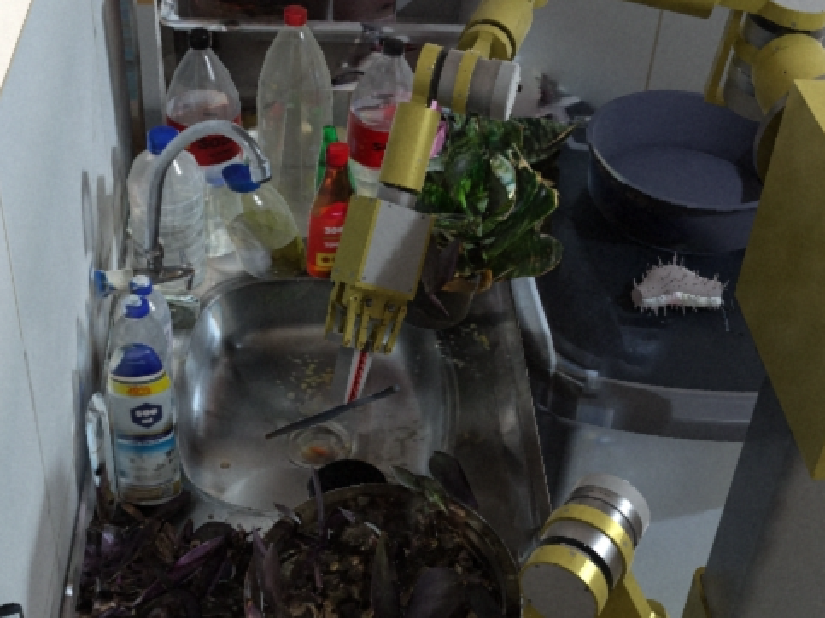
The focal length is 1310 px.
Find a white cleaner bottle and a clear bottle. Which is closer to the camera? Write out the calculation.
White cleaner bottle: pixel (156, 448), depth ≈ 146.8 cm
Clear bottle: pixel (260, 229), depth ≈ 177.9 cm
Depths: 146.8 < 177.9
Answer: white cleaner bottle
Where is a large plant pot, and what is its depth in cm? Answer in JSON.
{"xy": [480, 538], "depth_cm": 133.3}
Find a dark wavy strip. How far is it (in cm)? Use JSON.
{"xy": [339, 408], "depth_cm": 138.2}
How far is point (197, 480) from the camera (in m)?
1.69
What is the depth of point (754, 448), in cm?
153.1
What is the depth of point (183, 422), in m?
1.69
